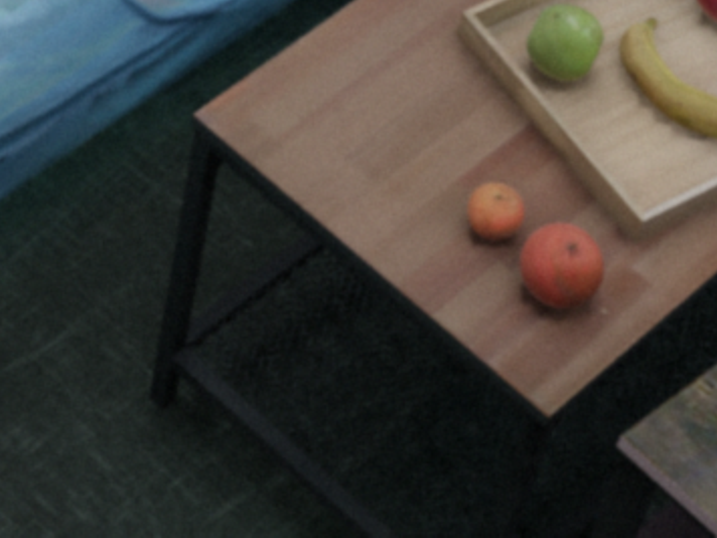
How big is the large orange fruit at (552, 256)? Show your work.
Physical size ≈ 7.7 cm
Endpoints: (531, 235), (591, 295)
Size in pixels = √((591 − 531)² + (295 − 235)²) = 85 px
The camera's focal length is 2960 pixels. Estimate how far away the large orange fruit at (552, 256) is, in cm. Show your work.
Distance = focal length × physical size ÷ size in pixels = 2960 × 7.7 ÷ 85 = 268.1 cm
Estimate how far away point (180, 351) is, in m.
3.080
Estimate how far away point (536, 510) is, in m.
3.024
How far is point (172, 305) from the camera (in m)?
3.016
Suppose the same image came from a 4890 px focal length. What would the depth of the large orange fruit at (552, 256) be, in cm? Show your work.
Distance = focal length × physical size ÷ size in pixels = 4890 × 7.7 ÷ 85 = 443.0 cm
